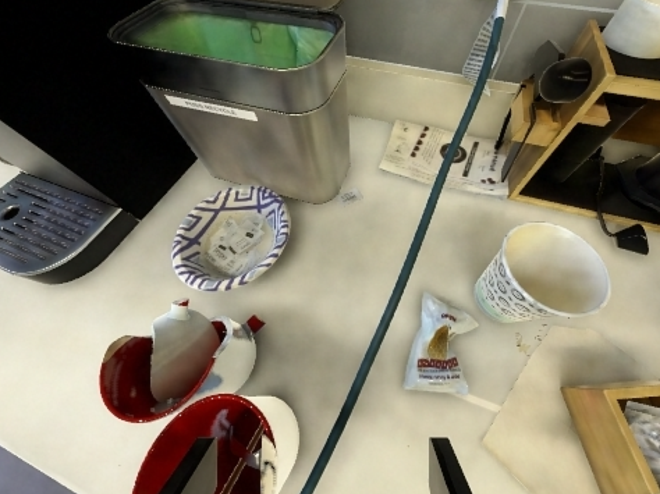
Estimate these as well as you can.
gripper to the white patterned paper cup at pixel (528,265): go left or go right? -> right
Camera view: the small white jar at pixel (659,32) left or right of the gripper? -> right
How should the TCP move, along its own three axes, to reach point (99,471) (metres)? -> left by 0.231, then down by 0.149, then forward by 0.134
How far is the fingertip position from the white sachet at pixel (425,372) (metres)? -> 0.191
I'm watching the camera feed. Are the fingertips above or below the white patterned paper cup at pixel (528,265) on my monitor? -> below
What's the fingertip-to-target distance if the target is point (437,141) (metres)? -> 0.446
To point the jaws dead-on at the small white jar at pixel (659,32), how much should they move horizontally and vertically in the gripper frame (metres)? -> right by 0.293, then up by 0.264
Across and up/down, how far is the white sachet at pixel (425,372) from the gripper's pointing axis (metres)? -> right by 0.087, then down by 0.068
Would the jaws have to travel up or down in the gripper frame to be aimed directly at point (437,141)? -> up
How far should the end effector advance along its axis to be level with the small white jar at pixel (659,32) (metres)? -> 0.122
